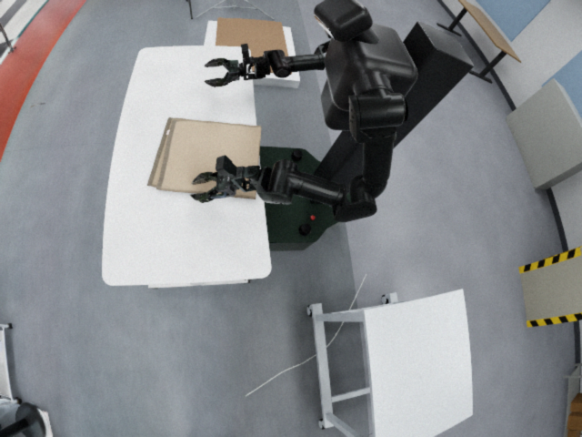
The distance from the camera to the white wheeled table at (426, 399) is 0.98 m.
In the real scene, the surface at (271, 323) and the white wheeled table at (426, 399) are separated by 1.00 m, point to point.
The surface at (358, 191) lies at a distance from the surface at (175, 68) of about 1.05 m.
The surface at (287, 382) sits 1.55 m from the camera.
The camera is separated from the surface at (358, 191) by 0.85 m.
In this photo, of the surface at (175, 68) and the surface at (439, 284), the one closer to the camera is the surface at (175, 68).
